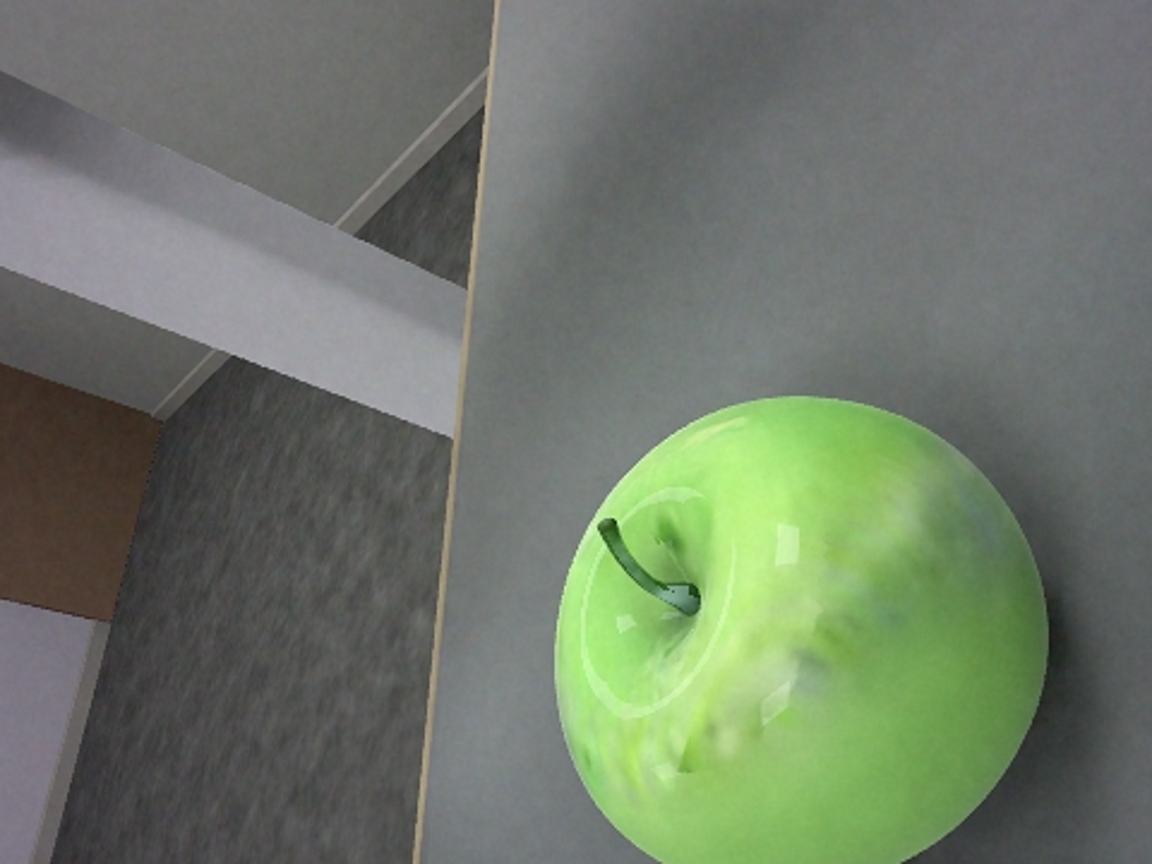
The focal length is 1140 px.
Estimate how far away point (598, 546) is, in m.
0.19
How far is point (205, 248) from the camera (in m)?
0.77
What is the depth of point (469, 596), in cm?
35.7
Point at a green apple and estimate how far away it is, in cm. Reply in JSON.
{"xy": [714, 666], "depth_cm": 15.8}
